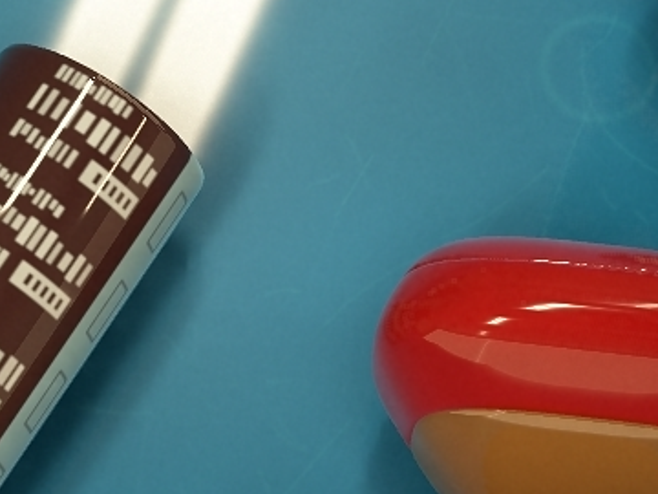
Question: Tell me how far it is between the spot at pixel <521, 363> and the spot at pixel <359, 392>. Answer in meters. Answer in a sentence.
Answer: A straight line from the spot at pixel <521, 363> to the spot at pixel <359, 392> would be 0.048 meters long.

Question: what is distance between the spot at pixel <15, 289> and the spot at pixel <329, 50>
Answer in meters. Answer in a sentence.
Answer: Going straight from the spot at pixel <15, 289> to the spot at pixel <329, 50> covers 0.069 meters.

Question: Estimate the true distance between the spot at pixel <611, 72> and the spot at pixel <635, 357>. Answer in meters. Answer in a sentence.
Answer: A string stretched from the spot at pixel <611, 72> to the spot at pixel <635, 357> would measure 0.071 meters.

